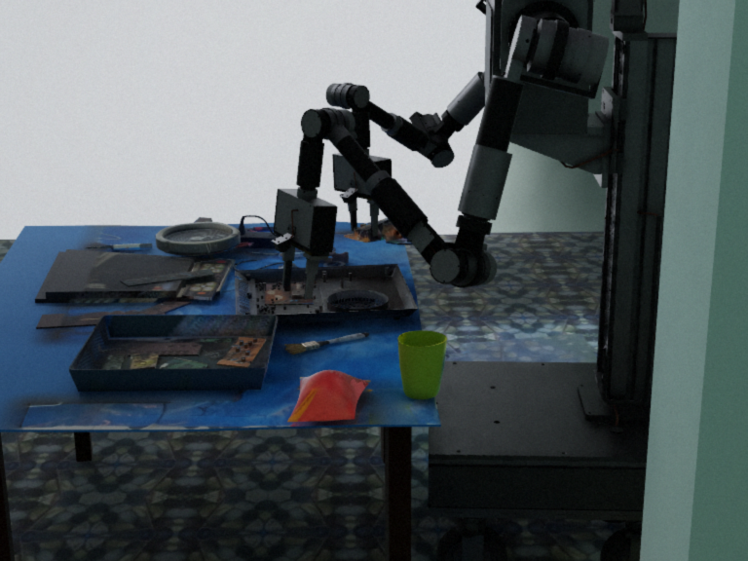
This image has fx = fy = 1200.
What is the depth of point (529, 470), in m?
2.37
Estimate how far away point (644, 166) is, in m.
2.38
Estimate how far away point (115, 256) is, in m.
2.78
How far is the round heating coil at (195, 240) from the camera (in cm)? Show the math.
Physical size ≈ 19.8 cm
Edges: (155, 240), (240, 240)
Size in the image = 240 - 155 = 85 px
Depth = focal length * physical size / size in the image = 1200 * 19.8 / 85 = 279.5 cm
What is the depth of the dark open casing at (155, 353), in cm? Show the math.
Physical size ≈ 35.0 cm
Edges: (77, 353), (270, 353)
Size in the image = 270 - 77 = 193 px
Depth = focal length * physical size / size in the image = 1200 * 35.0 / 193 = 217.6 cm
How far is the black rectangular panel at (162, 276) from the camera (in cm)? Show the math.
Physical size ≈ 41.3 cm
Edges: (46, 276), (228, 276)
Size in the image = 228 - 46 = 182 px
Depth = focal length * physical size / size in the image = 1200 * 41.3 / 182 = 272.3 cm
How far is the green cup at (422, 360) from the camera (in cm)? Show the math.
Physical size ≈ 12.1 cm
Edges: (422, 330), (422, 399)
Size in the image = 399 - 330 = 69 px
Depth = focal length * physical size / size in the image = 1200 * 12.1 / 69 = 210.4 cm
